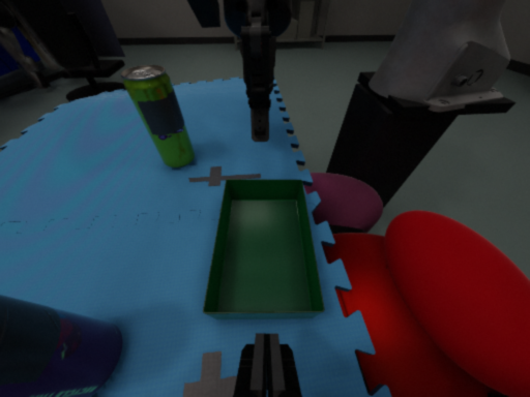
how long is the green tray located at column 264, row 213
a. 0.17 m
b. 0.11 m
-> a.
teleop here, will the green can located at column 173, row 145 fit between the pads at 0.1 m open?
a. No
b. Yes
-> b.
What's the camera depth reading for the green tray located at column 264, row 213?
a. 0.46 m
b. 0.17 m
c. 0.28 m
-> c.
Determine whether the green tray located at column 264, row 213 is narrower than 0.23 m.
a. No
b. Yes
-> b.
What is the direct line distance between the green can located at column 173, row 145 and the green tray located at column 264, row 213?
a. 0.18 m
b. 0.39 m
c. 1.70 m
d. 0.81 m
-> a.
